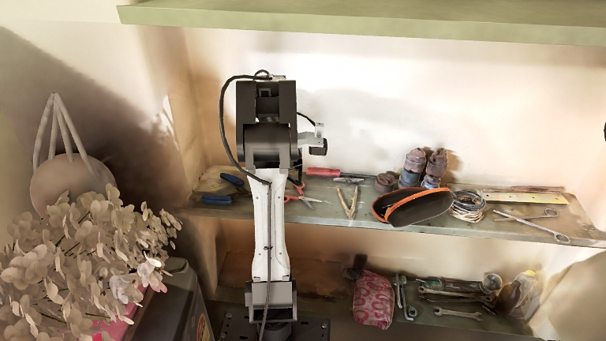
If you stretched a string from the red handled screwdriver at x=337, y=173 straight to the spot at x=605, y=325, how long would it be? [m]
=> 0.912
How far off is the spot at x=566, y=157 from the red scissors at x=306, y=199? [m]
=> 0.697
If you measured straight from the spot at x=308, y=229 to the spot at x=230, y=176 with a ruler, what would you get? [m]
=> 0.348
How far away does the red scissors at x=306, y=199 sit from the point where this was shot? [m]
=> 1.004
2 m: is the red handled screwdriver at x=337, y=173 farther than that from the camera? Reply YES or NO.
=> NO
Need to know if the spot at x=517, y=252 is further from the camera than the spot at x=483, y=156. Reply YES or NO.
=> YES
